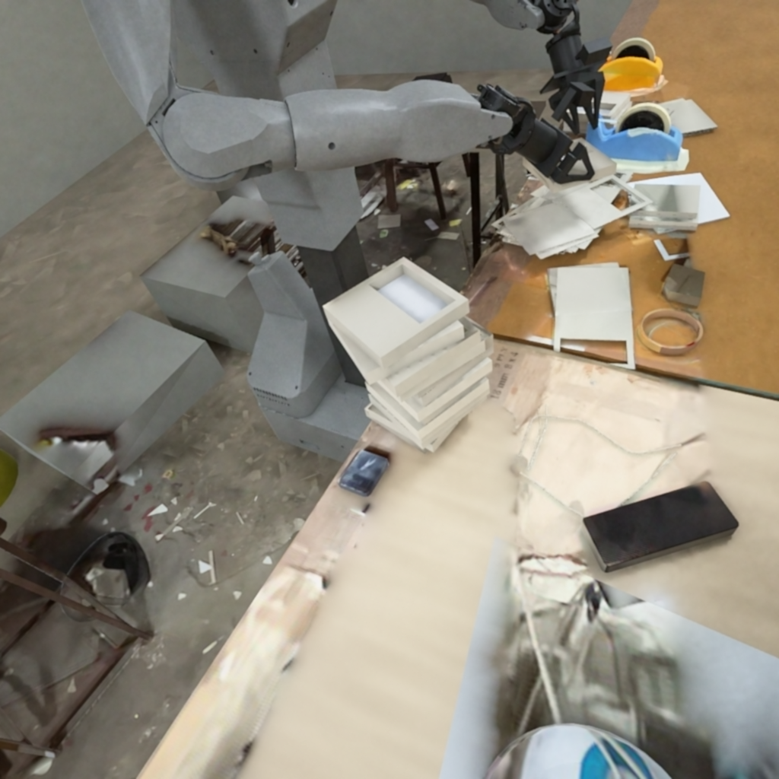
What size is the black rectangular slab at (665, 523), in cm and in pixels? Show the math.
Actual size ~ 16.4 cm
Edges: (589, 547), (726, 505)
Size in the image = sqrt((726 - 589)**2 + (547 - 505)**2) = 143 px
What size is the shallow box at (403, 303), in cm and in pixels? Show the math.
Actual size ~ 12.4 cm
Edges: (350, 339), (439, 280)
Size in the image = sqrt((439 - 350)**2 + (339 - 280)**2) = 107 px
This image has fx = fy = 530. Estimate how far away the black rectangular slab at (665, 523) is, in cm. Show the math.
Depth = focal length * actual size / size in the image = 530 * 16.4 / 143 = 60.8 cm
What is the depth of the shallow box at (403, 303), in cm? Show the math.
Depth = focal length * actual size / size in the image = 530 * 12.4 / 107 = 61.4 cm
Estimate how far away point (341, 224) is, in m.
1.260
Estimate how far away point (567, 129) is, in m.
1.287
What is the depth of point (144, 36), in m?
0.661
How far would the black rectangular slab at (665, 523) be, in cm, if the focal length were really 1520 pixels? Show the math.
Depth = focal length * actual size / size in the image = 1520 * 16.4 / 143 = 174.3 cm
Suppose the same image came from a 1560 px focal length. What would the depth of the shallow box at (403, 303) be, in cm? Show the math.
Depth = focal length * actual size / size in the image = 1560 * 12.4 / 107 = 180.8 cm
